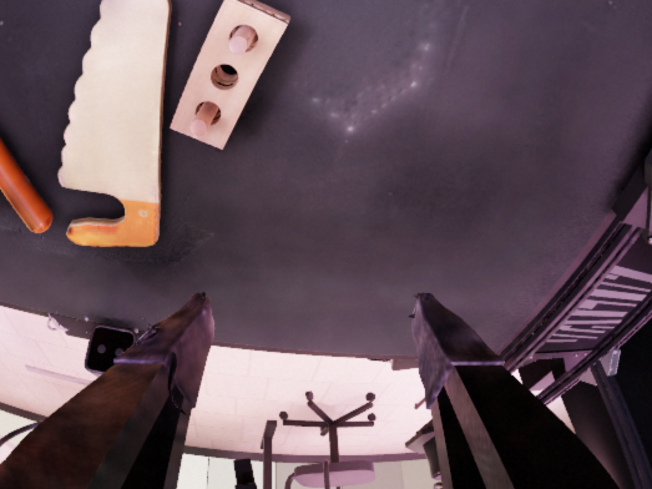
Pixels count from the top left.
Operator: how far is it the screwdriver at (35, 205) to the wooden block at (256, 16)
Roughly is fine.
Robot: 19 centimeters.
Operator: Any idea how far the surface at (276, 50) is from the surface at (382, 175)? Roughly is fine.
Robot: 10 centimeters.
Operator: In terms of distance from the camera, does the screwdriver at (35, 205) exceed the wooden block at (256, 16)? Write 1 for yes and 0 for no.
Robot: 1
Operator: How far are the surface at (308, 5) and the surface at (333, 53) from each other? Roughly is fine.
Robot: 3 centimeters.
